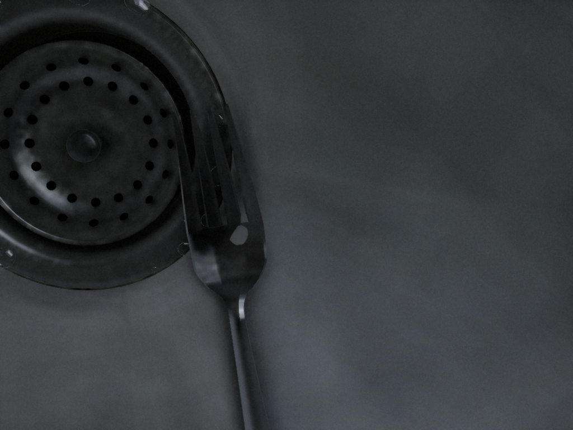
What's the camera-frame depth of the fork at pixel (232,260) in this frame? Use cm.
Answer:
Approximately 21.7 centimetres
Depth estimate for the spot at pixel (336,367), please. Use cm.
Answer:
Approximately 22.7 centimetres
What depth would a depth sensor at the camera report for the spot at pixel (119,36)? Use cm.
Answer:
Approximately 23.3 centimetres
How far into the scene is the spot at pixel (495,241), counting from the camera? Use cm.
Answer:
Approximately 21.5 centimetres
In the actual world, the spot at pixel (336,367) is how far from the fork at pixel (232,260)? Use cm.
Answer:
Approximately 6.0 centimetres
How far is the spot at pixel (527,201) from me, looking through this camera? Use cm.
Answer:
Approximately 21.1 centimetres
